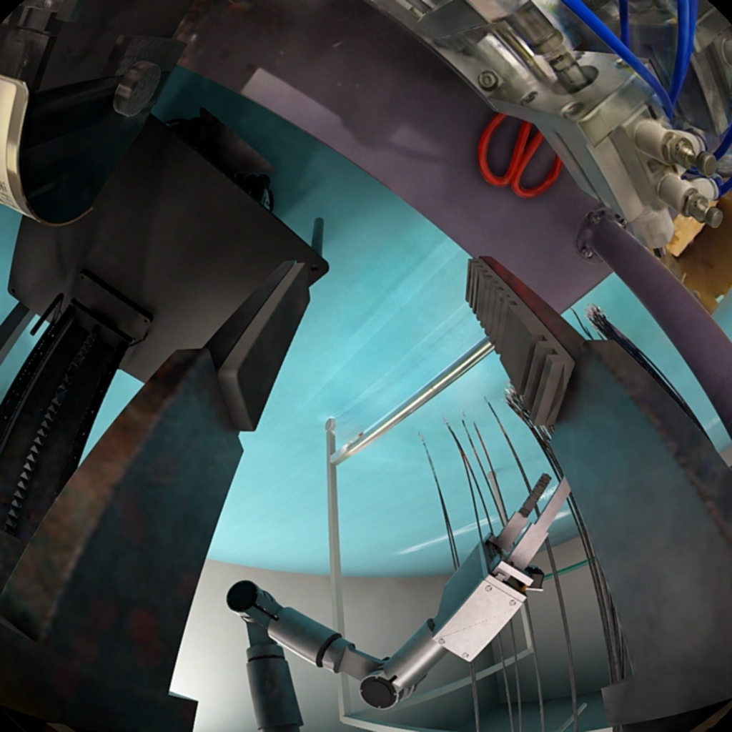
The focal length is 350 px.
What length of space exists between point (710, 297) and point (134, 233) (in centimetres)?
129.3

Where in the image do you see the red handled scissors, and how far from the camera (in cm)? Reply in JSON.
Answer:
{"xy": [515, 167], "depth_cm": 21.6}

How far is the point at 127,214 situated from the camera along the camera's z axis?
39.6 cm

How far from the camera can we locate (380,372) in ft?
3.93

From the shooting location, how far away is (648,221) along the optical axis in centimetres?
11.5

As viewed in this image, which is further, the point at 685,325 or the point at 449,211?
the point at 449,211

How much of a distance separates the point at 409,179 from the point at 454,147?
4.2 centimetres

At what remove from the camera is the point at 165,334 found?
574 mm

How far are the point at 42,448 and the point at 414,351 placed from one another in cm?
102.9

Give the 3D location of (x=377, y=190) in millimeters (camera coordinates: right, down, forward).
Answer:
(26, -407, 729)

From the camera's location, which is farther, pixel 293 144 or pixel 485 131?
pixel 293 144

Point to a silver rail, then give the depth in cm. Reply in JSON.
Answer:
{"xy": [467, 359], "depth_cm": 87.5}

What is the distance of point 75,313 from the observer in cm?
44.2

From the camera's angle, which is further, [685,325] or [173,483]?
[685,325]

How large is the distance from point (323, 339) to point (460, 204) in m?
0.84

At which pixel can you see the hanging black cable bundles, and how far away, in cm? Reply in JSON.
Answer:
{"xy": [610, 614], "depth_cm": 32.1}

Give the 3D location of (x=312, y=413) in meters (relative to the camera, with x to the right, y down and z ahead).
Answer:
(-0.210, 0.188, 1.344)

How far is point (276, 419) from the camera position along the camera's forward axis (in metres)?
1.36

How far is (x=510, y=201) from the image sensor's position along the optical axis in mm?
245

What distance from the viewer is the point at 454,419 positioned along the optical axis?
4.788 ft
